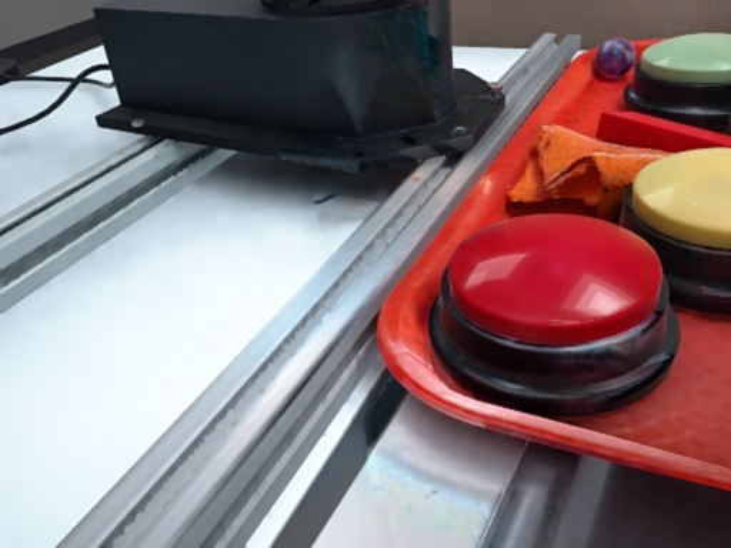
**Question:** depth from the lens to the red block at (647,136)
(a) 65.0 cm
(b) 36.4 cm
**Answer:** b

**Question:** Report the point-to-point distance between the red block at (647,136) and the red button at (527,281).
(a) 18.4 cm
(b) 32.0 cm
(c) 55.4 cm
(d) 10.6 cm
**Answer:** a

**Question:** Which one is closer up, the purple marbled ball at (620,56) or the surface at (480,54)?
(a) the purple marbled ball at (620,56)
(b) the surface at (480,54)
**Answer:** a

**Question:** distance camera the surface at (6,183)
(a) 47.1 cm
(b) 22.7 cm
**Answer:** a

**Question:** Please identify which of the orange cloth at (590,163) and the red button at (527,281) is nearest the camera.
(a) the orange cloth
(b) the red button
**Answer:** b

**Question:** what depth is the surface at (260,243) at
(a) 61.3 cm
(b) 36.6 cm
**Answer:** b

